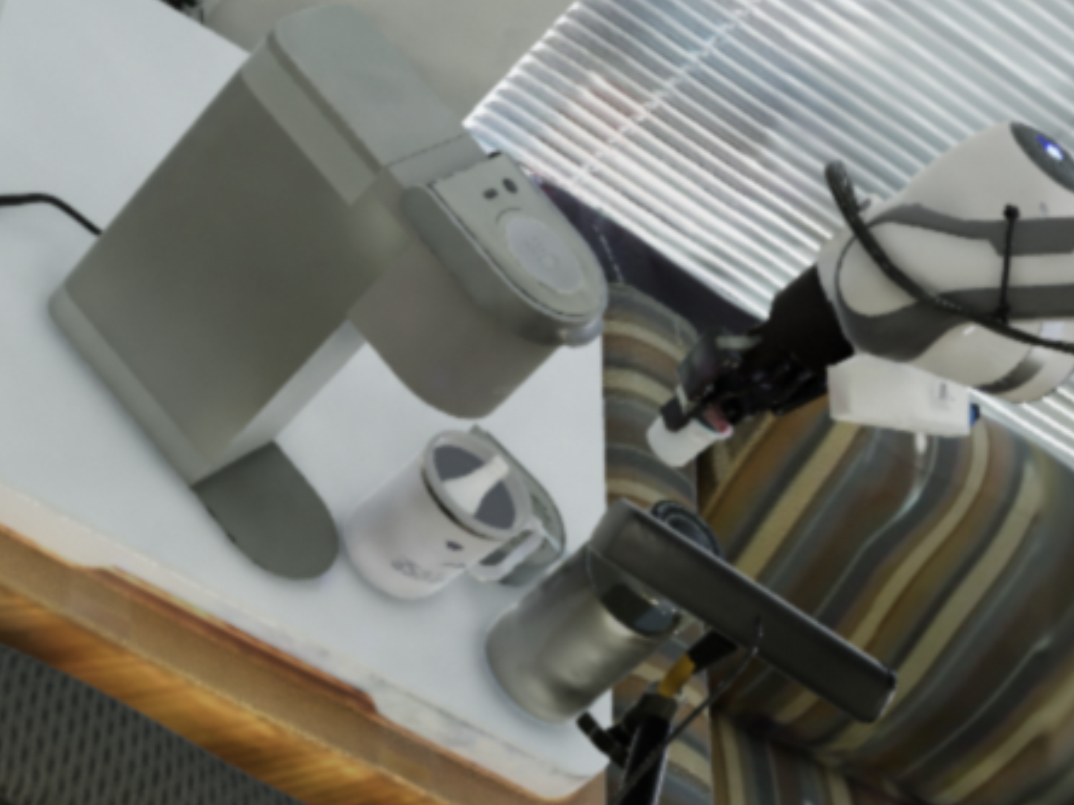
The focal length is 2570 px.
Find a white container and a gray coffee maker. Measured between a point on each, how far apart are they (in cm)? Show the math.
White container: pixel (405, 540), depth ≈ 179.8 cm
Gray coffee maker: pixel (221, 325), depth ≈ 172.4 cm
Offset across the image ≈ 19.6 cm
Depth offset = 179.8 - 172.4 = 7.4 cm
Straight-line distance = √(offset across the image² + depth offset²) = √(19.6² + 7.4²) = 21.0 cm
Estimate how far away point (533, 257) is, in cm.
163.0
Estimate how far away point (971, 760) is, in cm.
244.7
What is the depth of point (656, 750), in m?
1.260
